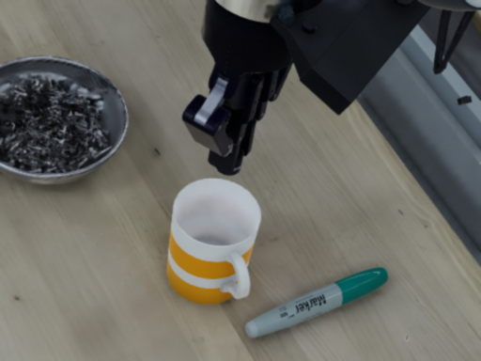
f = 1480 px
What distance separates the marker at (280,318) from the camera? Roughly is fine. ~1.2m.
